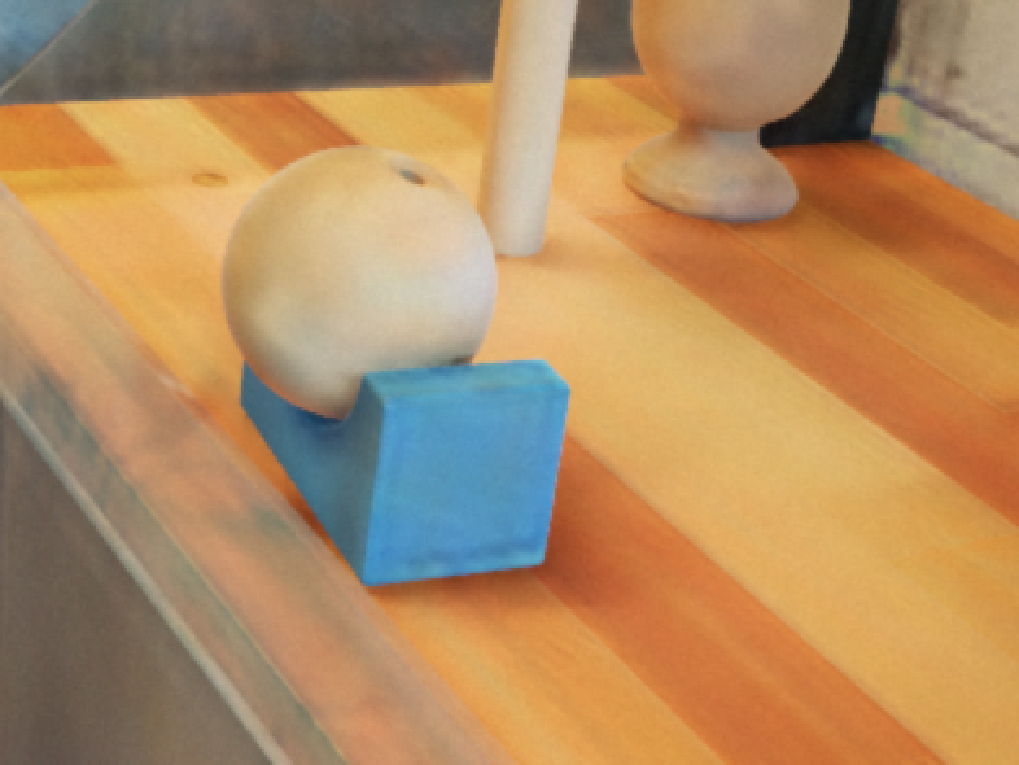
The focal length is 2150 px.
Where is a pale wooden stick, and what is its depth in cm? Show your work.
Position in the image: (514, 203)
Endpoints: (498, 36), (569, 46)
Size in pixels = √((569 − 498)² + (46 − 36)²) = 72 px
Actual size ≈ 1.5 cm
Depth = focal length × actual size ÷ size in pixels = 2150 × 1.5 ÷ 72 = 44.8 cm
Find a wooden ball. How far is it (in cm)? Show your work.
Position in the image: (382, 278)
Endpoints: (230, 329), (479, 218)
Size in pixels = √((479 − 230)² + (329 − 218)²) = 273 px
Actual size ≈ 4.1 cm
Depth = focal length × actual size ÷ size in pixels = 2150 × 4.1 ÷ 273 = 32.3 cm
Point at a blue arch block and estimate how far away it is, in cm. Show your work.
Position in the image: (382, 468)
Endpoints: (404, 368), (406, 580)
Size in pixels = √((406 − 404)² + (580 − 368)²) = 212 px
Actual size ≈ 3.3 cm
Depth = focal length × actual size ÷ size in pixels = 2150 × 3.3 ÷ 212 = 33.5 cm
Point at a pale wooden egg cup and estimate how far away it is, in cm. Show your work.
Position in the image: (748, 9)
Endpoints: (640, 60), (816, 90)
Size in pixels = √((816 − 640)² + (90 − 60)²) = 179 px
Actual size ≈ 4.0 cm
Depth = focal length × actual size ÷ size in pixels = 2150 × 4.0 ÷ 179 = 48.0 cm
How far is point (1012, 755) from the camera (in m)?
0.31
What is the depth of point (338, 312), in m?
0.31
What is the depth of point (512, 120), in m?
0.44
